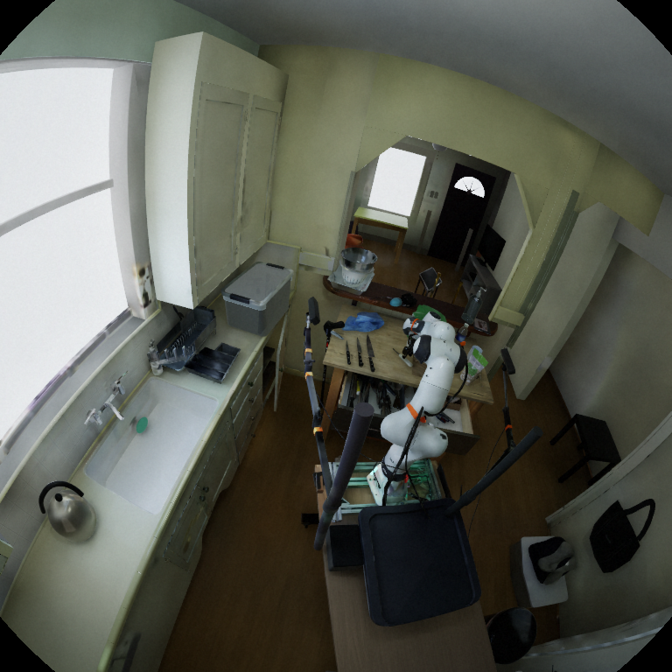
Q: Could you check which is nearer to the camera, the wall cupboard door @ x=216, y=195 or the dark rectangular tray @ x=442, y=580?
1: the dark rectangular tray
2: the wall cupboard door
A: 1
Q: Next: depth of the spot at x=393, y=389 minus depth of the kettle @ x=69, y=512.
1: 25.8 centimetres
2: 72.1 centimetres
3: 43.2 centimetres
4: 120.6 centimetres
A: 4
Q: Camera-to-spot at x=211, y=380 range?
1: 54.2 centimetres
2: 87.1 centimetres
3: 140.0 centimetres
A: 3
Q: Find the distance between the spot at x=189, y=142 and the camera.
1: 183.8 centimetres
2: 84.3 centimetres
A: 2
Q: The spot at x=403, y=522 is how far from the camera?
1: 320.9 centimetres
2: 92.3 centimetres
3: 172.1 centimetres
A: 2
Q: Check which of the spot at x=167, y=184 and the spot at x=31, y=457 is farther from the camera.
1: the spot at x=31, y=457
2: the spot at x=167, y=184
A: 2
